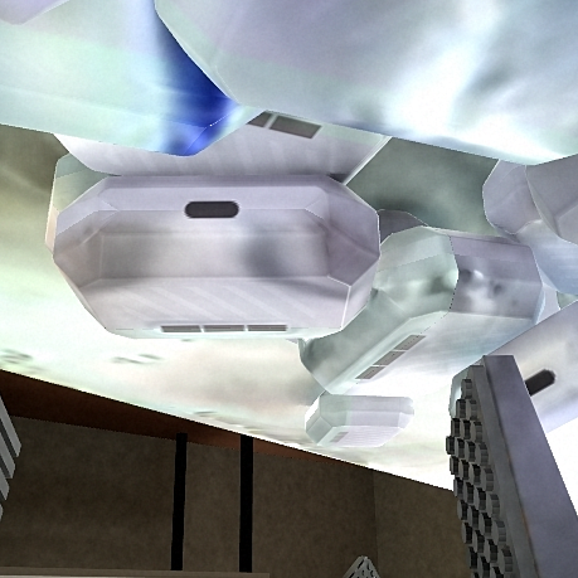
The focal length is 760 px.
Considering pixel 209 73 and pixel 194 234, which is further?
pixel 194 234

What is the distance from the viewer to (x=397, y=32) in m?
0.071

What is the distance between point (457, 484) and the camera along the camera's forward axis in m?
0.122

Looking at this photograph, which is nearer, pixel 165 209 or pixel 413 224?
pixel 165 209

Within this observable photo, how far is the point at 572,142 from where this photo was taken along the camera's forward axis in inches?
3.53

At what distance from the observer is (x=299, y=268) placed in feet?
0.420

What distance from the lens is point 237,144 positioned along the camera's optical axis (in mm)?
127

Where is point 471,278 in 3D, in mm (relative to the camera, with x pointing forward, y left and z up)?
(152, -36, 2)

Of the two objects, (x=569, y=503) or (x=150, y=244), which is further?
(x=150, y=244)

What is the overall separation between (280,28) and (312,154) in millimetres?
61

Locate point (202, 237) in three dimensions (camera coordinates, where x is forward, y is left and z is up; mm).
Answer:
(126, 14, 9)

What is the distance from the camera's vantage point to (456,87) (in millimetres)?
79

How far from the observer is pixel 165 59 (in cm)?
8.9

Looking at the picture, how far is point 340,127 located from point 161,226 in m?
0.033

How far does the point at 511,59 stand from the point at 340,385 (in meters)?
0.117

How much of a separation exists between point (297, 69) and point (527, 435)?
0.206 feet

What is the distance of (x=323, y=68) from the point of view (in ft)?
0.243
